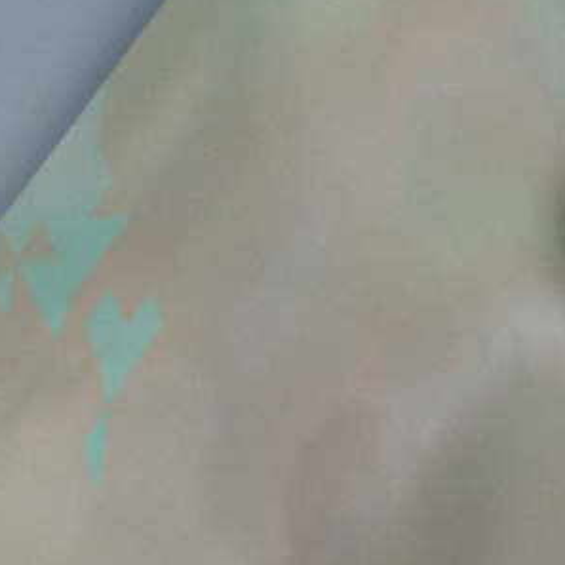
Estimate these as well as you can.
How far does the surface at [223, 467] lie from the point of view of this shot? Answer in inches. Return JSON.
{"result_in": 5.6}
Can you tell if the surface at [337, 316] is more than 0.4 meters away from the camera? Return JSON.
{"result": false}
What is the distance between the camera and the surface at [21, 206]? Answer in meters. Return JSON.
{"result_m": 0.135}
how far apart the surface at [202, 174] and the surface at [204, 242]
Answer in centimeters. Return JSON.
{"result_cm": 0.7}
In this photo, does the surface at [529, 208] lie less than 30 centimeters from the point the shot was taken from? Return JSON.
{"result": true}
